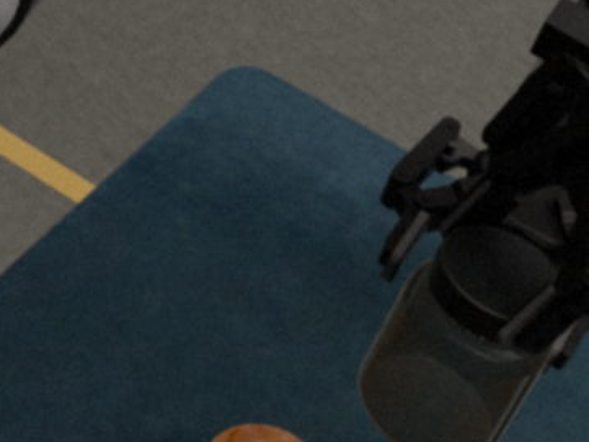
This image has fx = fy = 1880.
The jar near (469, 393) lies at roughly 0.89 m from the camera.
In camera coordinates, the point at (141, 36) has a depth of 2.83 m.
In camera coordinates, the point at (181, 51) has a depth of 2.84 m.
